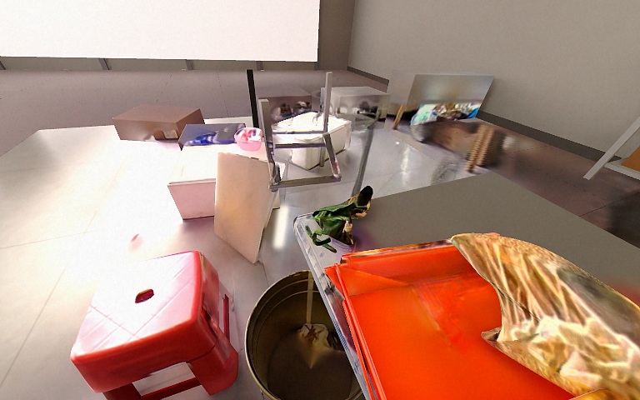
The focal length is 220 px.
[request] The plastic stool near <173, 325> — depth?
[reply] I'd say 493mm.
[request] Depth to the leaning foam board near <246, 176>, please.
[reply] About 985mm.
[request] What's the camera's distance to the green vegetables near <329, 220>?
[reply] That's 447mm.
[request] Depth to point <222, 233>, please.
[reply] 1103mm or so.
